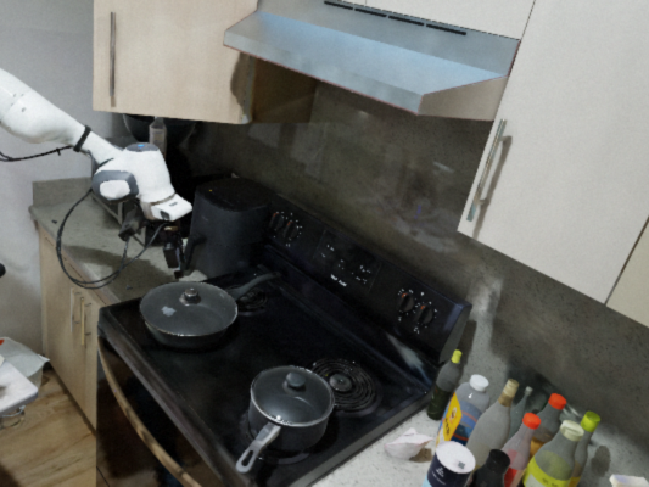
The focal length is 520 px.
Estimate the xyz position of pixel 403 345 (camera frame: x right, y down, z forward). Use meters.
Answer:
(0.222, 0.285, 1.456)

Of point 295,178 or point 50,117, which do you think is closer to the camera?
point 50,117

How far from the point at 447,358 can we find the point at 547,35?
83.5cm

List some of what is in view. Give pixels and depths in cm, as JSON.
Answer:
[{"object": "glass lid", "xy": [219, 307], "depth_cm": 143.8}, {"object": "black air fryer", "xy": [231, 200], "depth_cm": 175.9}, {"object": "oven door", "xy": [140, 454], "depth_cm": 142.2}, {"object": "dark gray pot", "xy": [264, 424], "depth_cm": 112.3}]

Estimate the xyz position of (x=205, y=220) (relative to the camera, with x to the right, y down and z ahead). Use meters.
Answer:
(-0.407, -0.077, 1.764)

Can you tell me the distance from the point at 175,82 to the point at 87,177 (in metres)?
0.980

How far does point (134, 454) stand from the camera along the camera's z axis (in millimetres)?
1455

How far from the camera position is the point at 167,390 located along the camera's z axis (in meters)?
1.235

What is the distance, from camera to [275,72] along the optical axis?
5.052 feet

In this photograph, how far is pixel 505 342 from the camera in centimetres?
136.2

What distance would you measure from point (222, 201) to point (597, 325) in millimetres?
1160

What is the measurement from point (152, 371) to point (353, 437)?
51.5cm

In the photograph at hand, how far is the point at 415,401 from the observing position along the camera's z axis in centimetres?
137.8

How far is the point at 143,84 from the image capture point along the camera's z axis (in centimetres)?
137.7

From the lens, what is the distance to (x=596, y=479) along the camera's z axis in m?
1.258

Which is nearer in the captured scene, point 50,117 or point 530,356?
point 50,117

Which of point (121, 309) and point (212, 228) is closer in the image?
point (121, 309)

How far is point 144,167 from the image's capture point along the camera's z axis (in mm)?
1208
